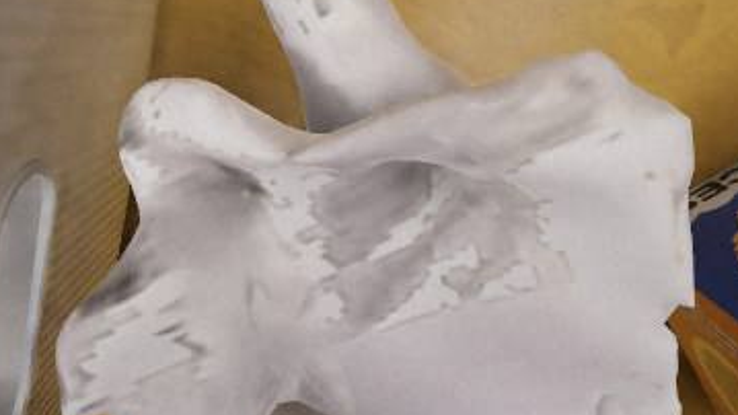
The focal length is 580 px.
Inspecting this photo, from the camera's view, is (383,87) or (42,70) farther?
(42,70)

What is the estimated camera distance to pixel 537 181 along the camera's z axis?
0.295ft

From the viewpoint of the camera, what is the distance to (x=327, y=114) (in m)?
0.119

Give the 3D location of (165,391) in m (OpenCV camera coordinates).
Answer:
(-0.034, 0.031, 0.094)

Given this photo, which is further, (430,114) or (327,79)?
(327,79)

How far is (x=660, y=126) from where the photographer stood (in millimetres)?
84

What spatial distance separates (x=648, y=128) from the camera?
0.083m

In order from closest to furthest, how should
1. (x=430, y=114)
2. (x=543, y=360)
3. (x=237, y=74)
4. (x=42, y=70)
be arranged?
(x=430, y=114)
(x=543, y=360)
(x=42, y=70)
(x=237, y=74)

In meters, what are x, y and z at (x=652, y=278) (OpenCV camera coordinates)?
(0.044, 0.011, 0.093)

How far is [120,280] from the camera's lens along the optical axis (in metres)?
0.088

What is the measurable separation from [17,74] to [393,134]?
4.23 inches

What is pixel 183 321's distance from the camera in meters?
0.091

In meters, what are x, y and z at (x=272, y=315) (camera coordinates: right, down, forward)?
(-0.018, 0.020, 0.107)

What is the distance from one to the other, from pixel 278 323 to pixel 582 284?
2.15 inches

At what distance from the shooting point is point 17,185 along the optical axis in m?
0.149

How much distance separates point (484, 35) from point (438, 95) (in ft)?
0.624

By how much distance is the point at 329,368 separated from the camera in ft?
0.375

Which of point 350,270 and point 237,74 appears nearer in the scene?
point 350,270

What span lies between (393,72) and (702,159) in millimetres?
230

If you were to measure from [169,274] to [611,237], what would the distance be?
70 millimetres

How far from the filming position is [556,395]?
0.367 ft

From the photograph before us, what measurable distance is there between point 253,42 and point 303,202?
17.7 centimetres

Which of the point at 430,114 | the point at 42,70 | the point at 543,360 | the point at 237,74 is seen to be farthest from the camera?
the point at 237,74
